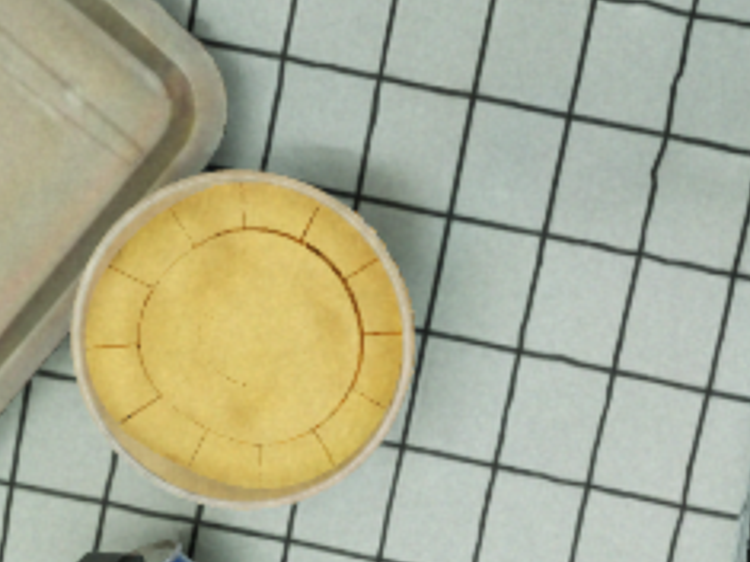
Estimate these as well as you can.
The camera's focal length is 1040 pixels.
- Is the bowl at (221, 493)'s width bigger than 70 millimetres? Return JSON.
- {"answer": true}
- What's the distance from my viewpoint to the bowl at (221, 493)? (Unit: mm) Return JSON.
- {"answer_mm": 361}
